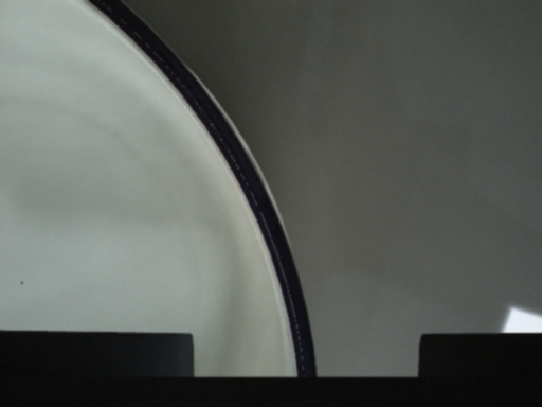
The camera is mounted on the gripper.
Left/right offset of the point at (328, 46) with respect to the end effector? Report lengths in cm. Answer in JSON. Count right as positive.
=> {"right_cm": 0.8}
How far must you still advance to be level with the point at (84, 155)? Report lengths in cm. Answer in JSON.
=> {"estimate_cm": 5.7}
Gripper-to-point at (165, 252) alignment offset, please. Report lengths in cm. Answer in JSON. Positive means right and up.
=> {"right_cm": -3.1, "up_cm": 0.6}
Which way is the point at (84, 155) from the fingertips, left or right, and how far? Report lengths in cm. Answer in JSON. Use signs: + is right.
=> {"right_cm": -5.0}
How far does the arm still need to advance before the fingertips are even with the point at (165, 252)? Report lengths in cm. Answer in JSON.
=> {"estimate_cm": 5.4}
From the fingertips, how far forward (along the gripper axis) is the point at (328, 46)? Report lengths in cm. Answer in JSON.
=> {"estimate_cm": 5.7}
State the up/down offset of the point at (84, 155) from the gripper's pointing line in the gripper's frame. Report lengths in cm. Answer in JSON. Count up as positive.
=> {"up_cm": 3.0}
